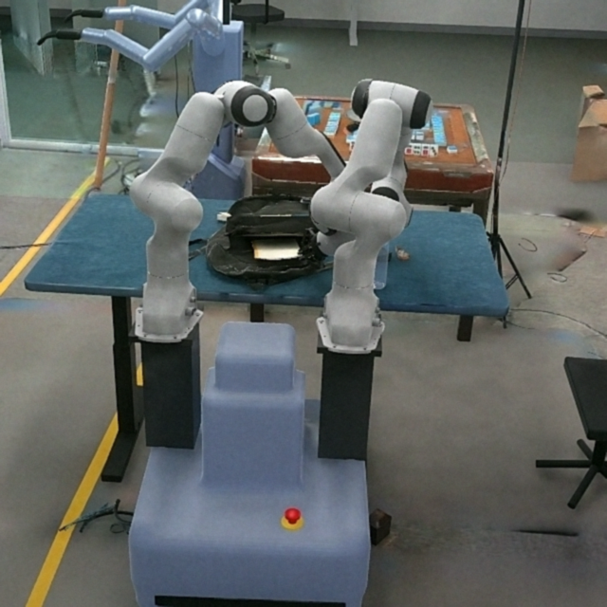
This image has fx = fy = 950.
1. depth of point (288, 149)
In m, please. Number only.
2.53
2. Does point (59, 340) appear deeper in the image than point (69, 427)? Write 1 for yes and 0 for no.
1
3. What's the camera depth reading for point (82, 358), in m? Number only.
3.92
